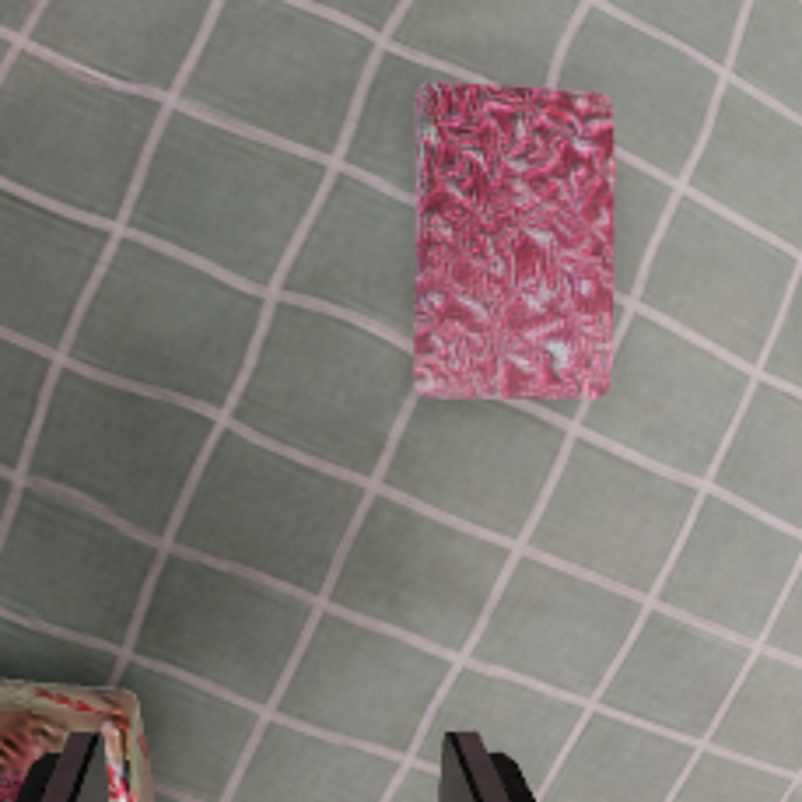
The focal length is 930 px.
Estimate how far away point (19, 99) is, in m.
0.239
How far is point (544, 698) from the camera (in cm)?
26.6
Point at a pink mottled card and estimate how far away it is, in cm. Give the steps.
Pixel: (478, 239)
Opposite edges: (513, 87), (513, 399)
Size in pixels = 399 − 87 = 312 px
Actual size ≈ 8.6 cm
Distance from the camera = focal length × actual size / size in pixels = 930 × 8.6 / 312 = 25.6 cm
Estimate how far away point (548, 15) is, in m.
0.233
